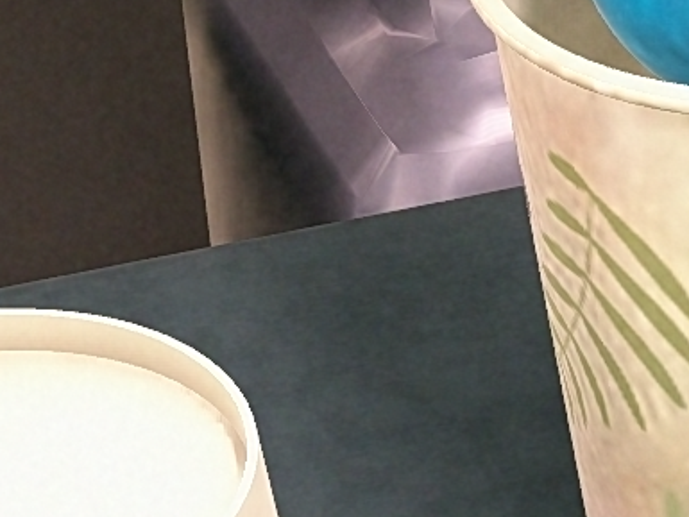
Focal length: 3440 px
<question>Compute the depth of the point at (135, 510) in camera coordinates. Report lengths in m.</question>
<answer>approx. 0.300 m</answer>
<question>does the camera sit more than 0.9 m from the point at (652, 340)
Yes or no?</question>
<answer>no</answer>
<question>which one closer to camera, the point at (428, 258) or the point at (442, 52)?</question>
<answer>the point at (428, 258)</answer>
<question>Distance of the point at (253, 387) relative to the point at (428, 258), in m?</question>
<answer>approx. 0.038 m</answer>
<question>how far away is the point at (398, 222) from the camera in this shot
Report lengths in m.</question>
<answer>approx. 0.489 m</answer>
